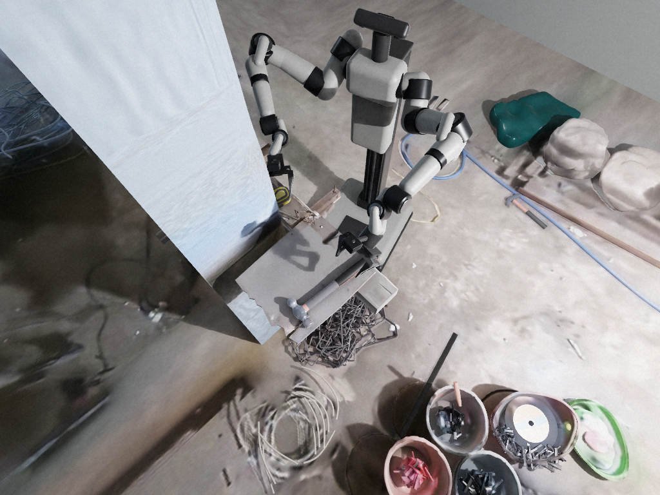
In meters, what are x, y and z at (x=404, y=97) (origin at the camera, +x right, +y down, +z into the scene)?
(0.257, -0.520, 1.219)

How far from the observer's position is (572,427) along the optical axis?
65.90 inches

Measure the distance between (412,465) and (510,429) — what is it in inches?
20.12

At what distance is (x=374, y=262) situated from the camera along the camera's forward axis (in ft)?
3.304

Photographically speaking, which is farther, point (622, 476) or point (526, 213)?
point (526, 213)

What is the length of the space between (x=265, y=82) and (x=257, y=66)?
0.060 meters

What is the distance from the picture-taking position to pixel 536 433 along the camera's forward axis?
1.687 m

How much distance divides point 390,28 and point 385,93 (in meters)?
0.197

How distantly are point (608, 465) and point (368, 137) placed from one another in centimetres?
191.1

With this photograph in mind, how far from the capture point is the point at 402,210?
97.1 cm

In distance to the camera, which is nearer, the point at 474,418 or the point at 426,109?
the point at 426,109

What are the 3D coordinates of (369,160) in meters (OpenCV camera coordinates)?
(0.201, -0.444, 1.793)

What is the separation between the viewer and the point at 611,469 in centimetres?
169.4

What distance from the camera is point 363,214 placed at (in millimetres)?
2173

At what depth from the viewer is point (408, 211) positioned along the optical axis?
2.188 metres

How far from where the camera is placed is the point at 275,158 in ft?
4.057

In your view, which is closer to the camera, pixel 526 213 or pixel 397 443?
pixel 397 443
